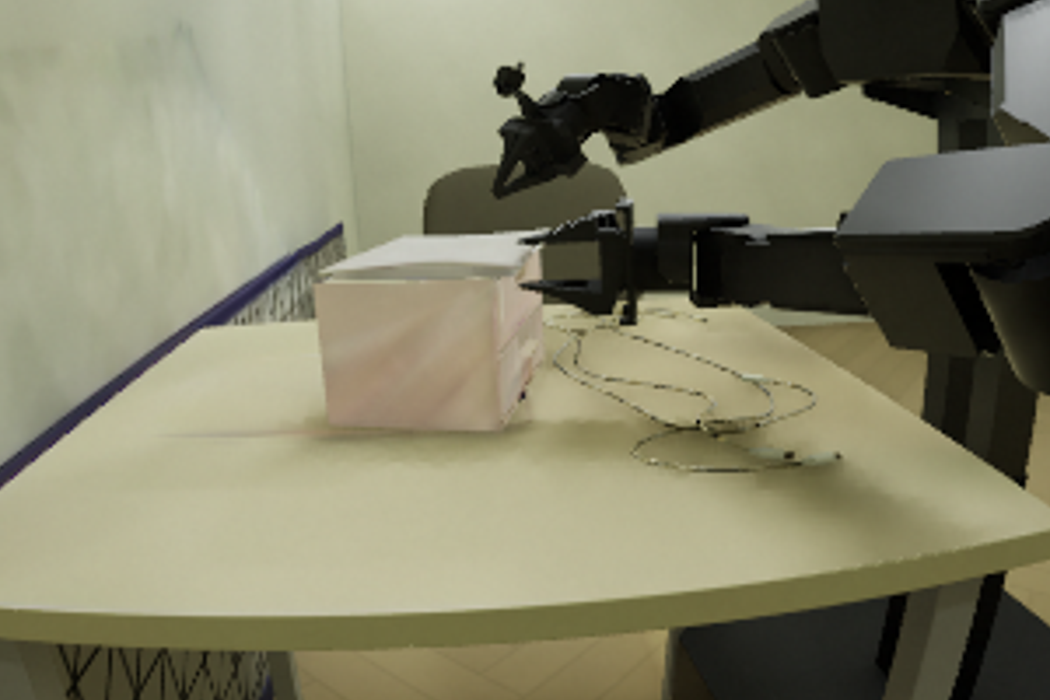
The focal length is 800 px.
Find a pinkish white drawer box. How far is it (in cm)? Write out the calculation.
Location: (463, 372)
Opposite edges: (427, 280), (444, 430)
Span in pixels = √((444 − 427)² + (430 − 280)²) = 151 px
True span ≈ 13.2 cm
Distance from the camera = focal length × true span ÷ span in pixels = 800 × 13.2 ÷ 151 = 69.9 cm
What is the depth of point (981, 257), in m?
0.33
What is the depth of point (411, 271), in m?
0.71
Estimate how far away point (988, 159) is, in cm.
35.8
